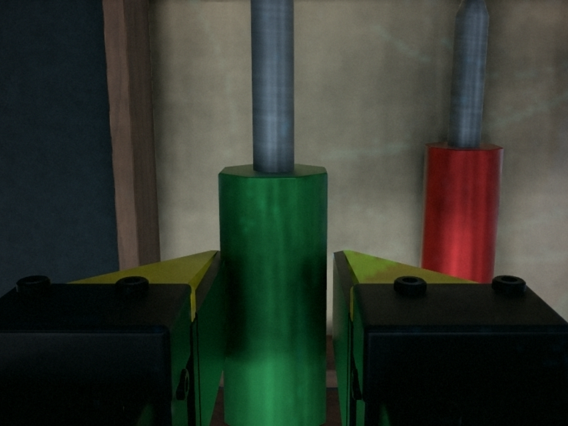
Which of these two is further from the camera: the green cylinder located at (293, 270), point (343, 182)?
As for the green cylinder located at (293, 270) and point (343, 182), the farther away is point (343, 182).
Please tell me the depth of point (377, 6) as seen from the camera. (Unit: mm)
The camera is separated from point (377, 6) by 159 millimeters.
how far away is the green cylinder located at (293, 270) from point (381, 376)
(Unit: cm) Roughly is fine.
Measured point to point, point (381, 376) and the green cylinder located at (293, 270) are 4 centimeters apart.
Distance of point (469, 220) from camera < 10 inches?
Yes
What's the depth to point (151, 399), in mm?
In camera coordinates, point (151, 399) has a depth of 62 millimeters.
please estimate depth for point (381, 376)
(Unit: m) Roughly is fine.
Measured from the camera, point (381, 376) is 0.06 meters away.
